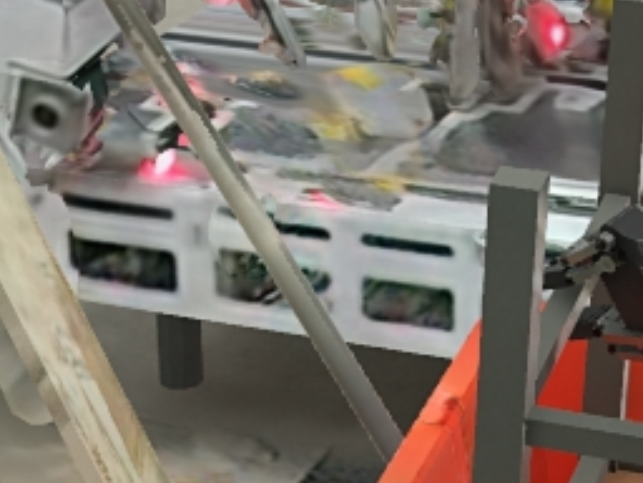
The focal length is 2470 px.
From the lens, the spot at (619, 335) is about 4.6 ft away.
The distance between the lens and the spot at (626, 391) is 5.4 ft.
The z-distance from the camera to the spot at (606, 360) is 5.3 ft.
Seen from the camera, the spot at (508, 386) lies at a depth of 4.2 ft.
